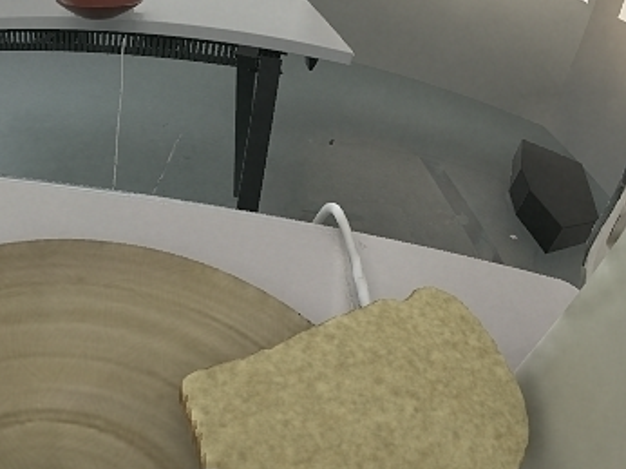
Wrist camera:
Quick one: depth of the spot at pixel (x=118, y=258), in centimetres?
It's about 21.7cm away.
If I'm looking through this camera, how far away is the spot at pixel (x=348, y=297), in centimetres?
About 27.9cm from the camera.
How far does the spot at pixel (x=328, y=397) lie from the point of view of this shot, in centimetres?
About 17.2cm from the camera.
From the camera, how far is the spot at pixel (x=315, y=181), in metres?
I'd estimate 1.892m.
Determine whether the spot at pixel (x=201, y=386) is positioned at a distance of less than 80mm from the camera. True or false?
false
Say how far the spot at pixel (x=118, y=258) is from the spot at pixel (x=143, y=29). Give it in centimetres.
Roughly 64.1cm in a straight line.
